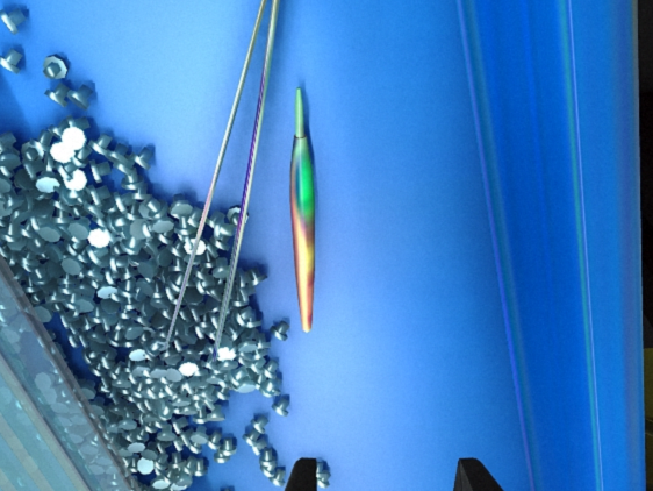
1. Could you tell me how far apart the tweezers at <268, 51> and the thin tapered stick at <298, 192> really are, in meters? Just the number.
0.040
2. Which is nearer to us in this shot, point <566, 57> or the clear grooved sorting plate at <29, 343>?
point <566, 57>
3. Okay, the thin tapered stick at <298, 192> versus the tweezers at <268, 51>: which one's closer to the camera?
tweezers
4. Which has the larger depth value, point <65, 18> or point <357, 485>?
point <357, 485>
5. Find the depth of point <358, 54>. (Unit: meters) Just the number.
0.169
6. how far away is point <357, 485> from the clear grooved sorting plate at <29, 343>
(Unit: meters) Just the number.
0.135
